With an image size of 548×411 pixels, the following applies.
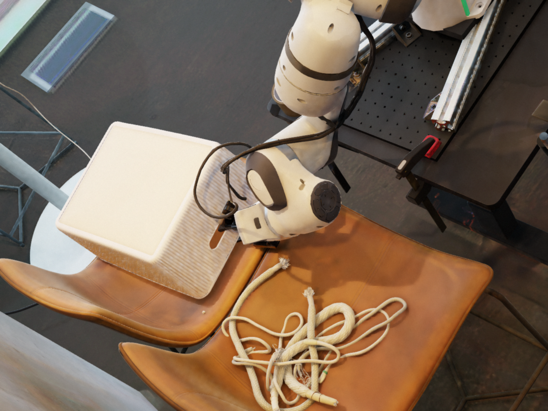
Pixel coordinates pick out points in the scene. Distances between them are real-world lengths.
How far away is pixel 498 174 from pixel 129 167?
752 millimetres

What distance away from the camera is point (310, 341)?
1558mm

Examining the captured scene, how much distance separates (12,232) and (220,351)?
176.9 cm

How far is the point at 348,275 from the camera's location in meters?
1.638

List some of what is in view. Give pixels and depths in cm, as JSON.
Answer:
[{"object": "white basket", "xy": [137, 165], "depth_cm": 177.1}, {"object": "white cord", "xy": [397, 313], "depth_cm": 151.8}, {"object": "braided white rope", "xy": [284, 264], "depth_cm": 167.9}, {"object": "thick white rope", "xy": [339, 306], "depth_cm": 159.4}]

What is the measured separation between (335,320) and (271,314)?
133mm

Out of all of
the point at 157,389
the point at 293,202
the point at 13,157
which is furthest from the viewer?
the point at 13,157

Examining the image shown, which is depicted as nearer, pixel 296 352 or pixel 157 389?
pixel 157 389

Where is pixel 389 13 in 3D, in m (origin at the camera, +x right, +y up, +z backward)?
(0.163, 0.272, -1.201)

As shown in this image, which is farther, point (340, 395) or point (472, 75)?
point (472, 75)

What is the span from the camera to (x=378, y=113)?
170.4 cm

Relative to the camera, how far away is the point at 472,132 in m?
1.589

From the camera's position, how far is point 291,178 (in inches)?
56.55

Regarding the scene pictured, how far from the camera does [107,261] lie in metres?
1.908

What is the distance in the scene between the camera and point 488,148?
155.4 cm

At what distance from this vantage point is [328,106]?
1.285 meters

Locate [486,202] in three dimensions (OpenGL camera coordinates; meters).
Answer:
(0.376, 0.006, -1.500)

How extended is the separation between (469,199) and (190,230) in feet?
1.734
